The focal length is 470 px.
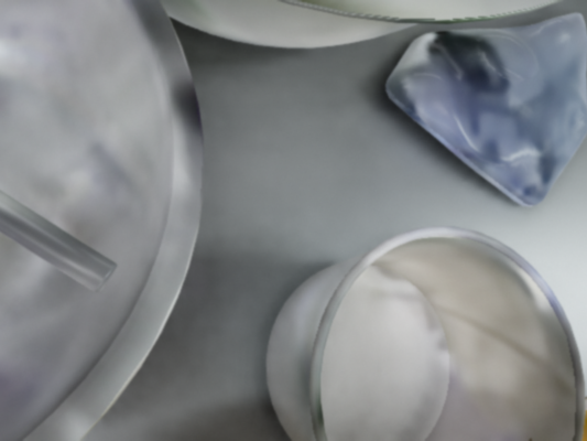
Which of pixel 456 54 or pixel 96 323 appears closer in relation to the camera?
pixel 96 323

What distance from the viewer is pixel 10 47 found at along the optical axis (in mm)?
203

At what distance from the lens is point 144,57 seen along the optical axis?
0.581 feet

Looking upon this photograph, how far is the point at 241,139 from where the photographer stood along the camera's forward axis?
0.886 ft

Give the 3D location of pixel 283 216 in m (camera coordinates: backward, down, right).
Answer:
(-0.269, -0.002, -0.006)

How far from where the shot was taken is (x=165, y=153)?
17.1cm

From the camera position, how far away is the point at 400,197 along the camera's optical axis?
0.297 m

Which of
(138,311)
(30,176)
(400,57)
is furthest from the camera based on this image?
(400,57)

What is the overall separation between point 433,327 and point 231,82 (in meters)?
0.185

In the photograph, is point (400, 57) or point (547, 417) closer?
point (547, 417)

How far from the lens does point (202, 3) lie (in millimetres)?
197

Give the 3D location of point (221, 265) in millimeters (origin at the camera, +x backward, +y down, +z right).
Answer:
(-252, 24, -38)

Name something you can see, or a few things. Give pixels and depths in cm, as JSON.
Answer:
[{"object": "crumpled bluish wrapper", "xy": [523, 141], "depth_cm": 30.3}]

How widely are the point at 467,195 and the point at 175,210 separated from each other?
21.7 cm

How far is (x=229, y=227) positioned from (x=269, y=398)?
0.092 metres

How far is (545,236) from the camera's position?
328 millimetres

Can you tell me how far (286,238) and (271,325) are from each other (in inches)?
1.92

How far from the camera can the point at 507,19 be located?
0.358 meters
